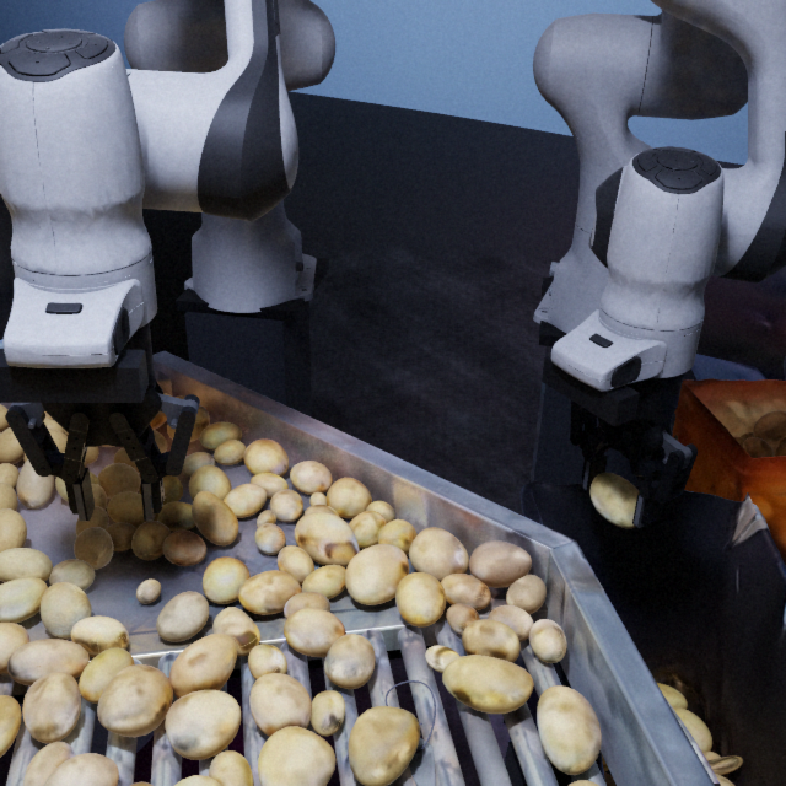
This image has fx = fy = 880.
Give me the width of the potato at pixel 342,663, please. Answer in centimeters. Answer in a sentence.
Answer: The physical width of the potato at pixel 342,663 comes out to 3.6 cm.
Tell me how wide the round brown potato at pixel 178,542 is. Answer in centimeters. Answer in a sentence.
Answer: To grasp the round brown potato at pixel 178,542, the gripper must open about 3.7 cm.
Which of the round brown potato at pixel 178,542 and the potato at pixel 342,663 is at the front, depth-wise? Answer in a sentence.
Answer: Of the round brown potato at pixel 178,542 and the potato at pixel 342,663, the shallower in depth is the potato.
